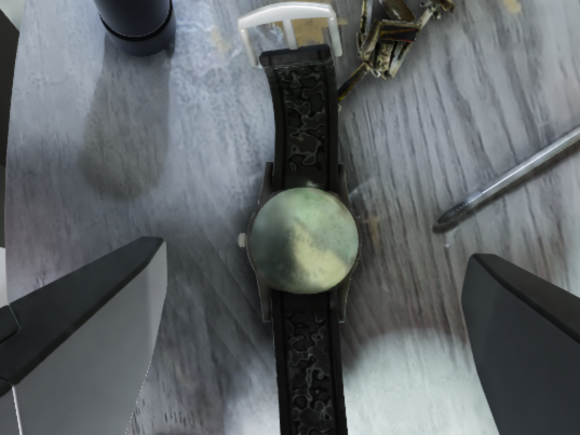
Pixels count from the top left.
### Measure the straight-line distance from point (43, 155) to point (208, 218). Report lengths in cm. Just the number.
6.8

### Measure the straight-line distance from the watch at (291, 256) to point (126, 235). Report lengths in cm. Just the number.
6.4

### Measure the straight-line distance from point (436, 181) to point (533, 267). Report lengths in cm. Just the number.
5.2

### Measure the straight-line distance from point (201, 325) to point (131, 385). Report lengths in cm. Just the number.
14.3

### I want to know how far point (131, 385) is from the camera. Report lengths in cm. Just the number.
9.0

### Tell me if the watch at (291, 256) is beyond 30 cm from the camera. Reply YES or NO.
NO

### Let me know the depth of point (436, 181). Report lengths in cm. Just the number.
24.6

